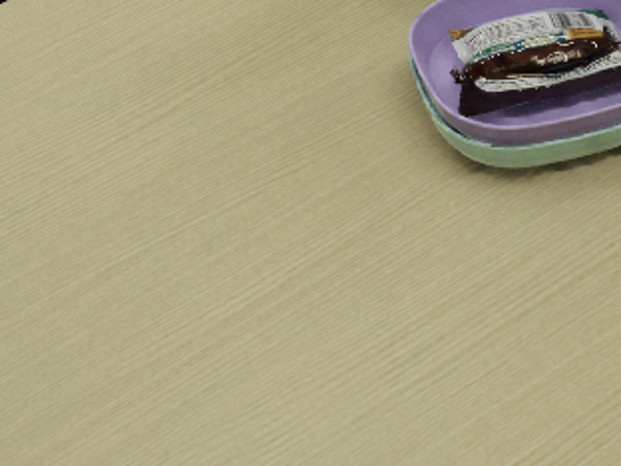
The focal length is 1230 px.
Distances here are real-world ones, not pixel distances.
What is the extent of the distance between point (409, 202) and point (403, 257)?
5.7 cm

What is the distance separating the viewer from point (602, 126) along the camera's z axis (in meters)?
0.901

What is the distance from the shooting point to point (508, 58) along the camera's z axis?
36.70 inches

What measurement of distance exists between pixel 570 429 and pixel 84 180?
0.433 m

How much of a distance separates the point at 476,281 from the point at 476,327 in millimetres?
41

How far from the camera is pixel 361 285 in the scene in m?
0.860

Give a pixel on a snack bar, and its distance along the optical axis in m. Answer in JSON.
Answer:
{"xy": [484, 96], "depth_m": 0.921}

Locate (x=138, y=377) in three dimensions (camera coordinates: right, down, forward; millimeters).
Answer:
(-116, 97, 824)

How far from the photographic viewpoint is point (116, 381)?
824 millimetres

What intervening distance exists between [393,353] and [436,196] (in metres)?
0.152

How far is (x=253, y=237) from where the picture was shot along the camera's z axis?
90.7 cm

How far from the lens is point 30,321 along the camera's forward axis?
87.3 cm

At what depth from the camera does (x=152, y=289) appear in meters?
0.881

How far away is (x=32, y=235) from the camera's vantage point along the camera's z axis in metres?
0.938

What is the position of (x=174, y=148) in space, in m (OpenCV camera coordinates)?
(-0.111, -0.069, 0.993)
